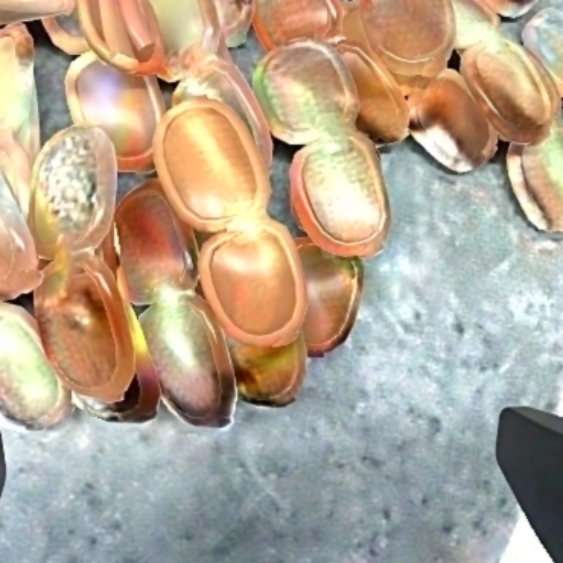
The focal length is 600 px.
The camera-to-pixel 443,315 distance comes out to 30.9 cm.
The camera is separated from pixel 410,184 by 31.6 cm.
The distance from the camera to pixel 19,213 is 19.9 cm.
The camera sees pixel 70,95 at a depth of 25.1 cm.
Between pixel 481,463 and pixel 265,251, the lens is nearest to pixel 265,251.
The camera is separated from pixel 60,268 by 21.2 cm.
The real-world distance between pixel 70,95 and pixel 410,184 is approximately 16.8 cm.
